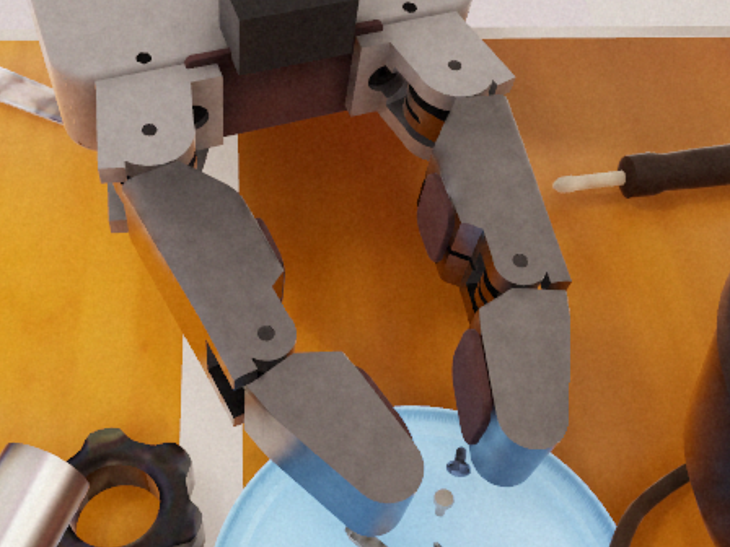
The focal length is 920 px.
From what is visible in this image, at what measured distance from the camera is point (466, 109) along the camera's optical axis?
31.4cm

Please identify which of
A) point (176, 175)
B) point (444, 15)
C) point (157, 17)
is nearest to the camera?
point (176, 175)

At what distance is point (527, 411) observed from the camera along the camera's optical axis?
0.26 m

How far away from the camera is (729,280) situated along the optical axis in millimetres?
245

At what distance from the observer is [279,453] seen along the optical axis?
267mm

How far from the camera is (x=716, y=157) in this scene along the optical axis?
382mm

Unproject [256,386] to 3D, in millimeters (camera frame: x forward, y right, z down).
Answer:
(253, -30, 31)

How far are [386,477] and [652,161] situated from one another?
19.9 centimetres

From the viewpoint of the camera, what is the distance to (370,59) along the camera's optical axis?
1.082 feet

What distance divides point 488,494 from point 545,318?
0.203 ft

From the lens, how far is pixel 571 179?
0.38 m

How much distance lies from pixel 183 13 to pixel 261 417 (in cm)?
14.7

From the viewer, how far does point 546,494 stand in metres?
0.29

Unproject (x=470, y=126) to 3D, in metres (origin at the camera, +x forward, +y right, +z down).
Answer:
(0.311, 0.035, -0.049)

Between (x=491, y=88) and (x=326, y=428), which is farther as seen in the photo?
(x=491, y=88)

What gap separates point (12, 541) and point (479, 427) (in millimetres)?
130

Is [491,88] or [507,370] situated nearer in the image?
[507,370]
